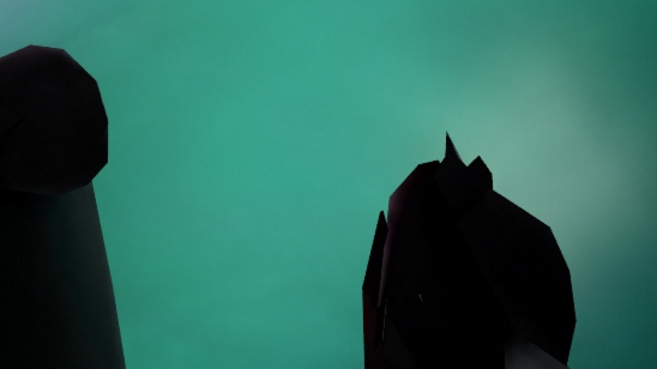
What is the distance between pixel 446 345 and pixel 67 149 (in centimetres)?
3.4

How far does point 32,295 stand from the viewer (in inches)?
2.72

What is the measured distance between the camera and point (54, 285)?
7.3 cm

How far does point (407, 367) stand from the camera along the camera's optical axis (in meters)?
0.08

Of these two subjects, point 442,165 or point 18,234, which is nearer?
point 18,234

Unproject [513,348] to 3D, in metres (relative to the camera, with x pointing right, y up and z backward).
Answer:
(0.015, -0.014, -0.076)

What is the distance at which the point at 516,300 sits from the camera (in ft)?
0.24

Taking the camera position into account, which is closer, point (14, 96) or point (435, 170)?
point (14, 96)

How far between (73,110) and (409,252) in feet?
0.11

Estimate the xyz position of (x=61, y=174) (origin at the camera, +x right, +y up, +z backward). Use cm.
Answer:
(-1.8, 0.1, -6.0)

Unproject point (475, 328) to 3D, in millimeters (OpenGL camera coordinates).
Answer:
(12, -12, -77)

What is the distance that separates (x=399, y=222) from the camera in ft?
0.29

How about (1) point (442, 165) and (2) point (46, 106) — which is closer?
(2) point (46, 106)

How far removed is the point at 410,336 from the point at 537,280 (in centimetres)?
1.1

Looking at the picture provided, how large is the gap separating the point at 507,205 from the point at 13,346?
4.3 centimetres

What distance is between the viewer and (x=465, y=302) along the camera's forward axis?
7.9 cm

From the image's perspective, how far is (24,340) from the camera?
0.226 feet

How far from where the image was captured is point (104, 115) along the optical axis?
0.07 metres

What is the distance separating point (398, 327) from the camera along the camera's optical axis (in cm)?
7.7
